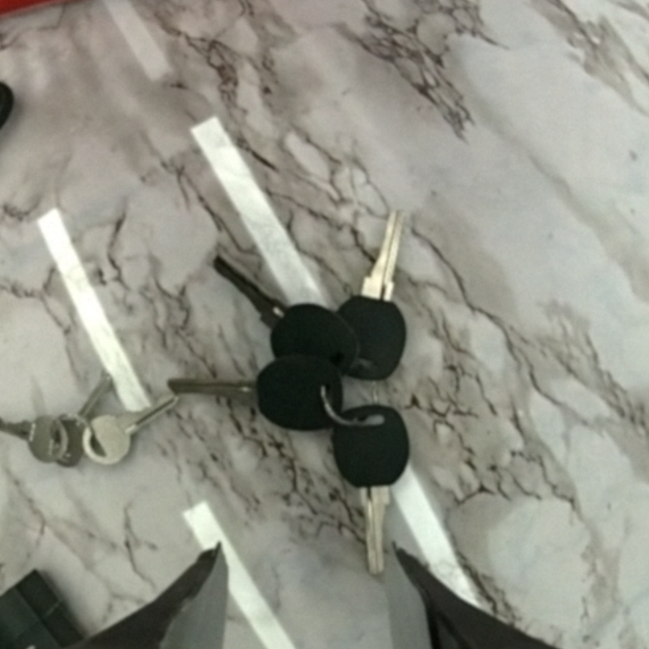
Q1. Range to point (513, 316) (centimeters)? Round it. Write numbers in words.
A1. Eighteen centimetres.

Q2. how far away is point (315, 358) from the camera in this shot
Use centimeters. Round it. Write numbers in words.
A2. Sixteen centimetres.

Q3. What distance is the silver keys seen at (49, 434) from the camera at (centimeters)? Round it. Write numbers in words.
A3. Seventeen centimetres.

